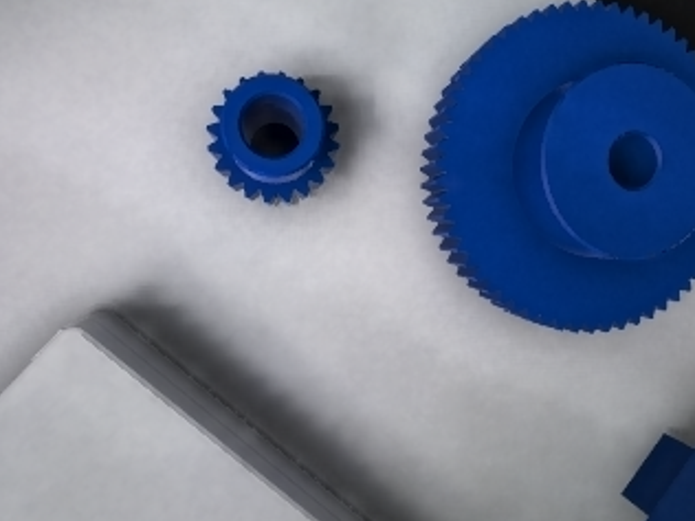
Depth of the blue block @ (693, 491) from the viewer? A rough figure will do. Say it as you would aloud. Answer: Nine centimetres.
What is the distance between the camera and the spot at (568, 493)? A rough figure will do. Say it as you would aloud. Answer: Eleven centimetres.
what is distance of the spot at (282, 464) to the camera
A rough figure will do. Say it as you would aloud. Answer: Nine centimetres.
